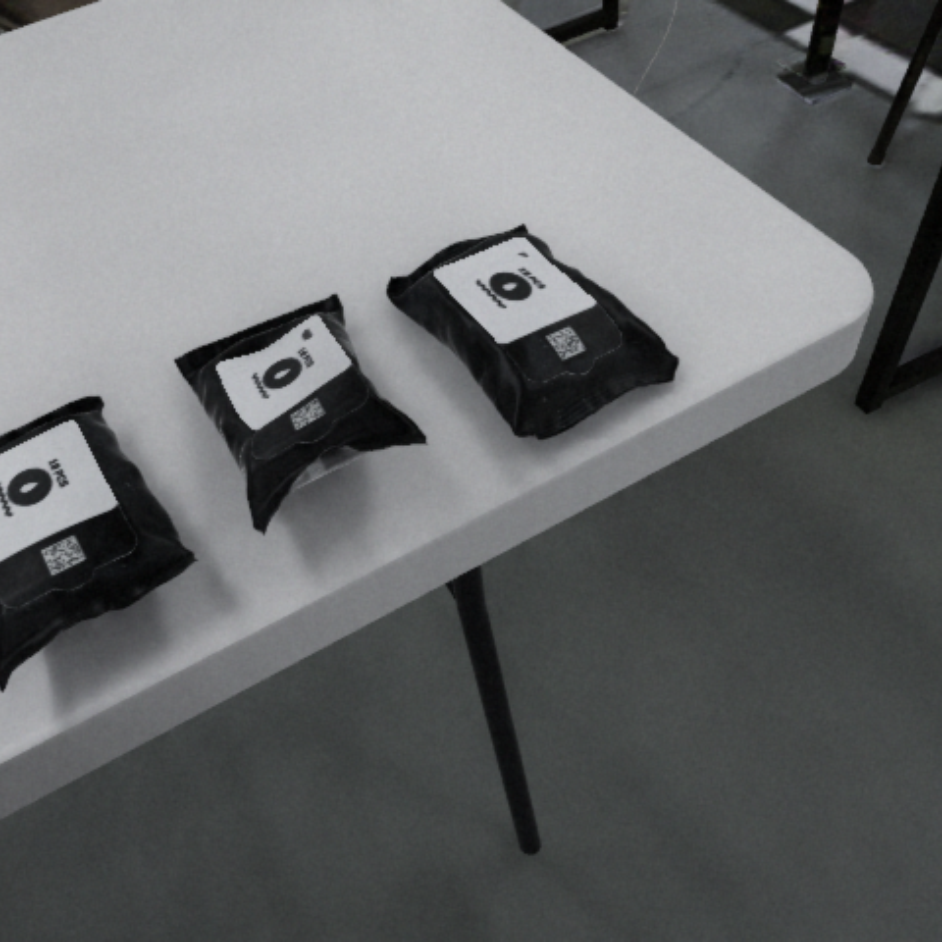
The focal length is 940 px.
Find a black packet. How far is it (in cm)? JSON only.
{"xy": [483, 307], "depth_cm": 44.0}
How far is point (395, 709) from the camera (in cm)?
116.3
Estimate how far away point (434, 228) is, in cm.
52.7
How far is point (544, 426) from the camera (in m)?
0.41
